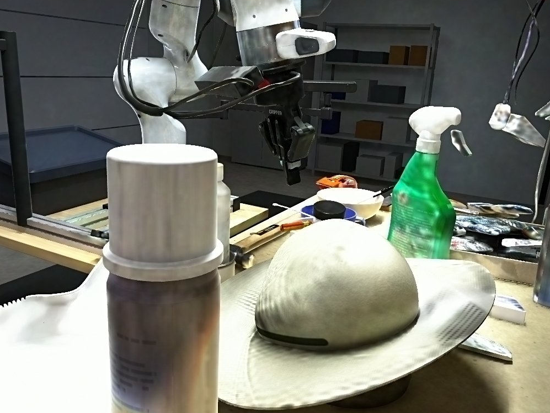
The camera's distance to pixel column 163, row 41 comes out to 118.5 cm.
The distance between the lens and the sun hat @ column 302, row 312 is 46.7 cm.
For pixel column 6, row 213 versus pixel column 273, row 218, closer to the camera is pixel column 273, row 218.
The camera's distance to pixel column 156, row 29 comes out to 116.7 cm.
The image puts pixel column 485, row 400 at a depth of 50.5 cm.
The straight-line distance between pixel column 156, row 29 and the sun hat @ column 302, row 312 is 91.3 cm.
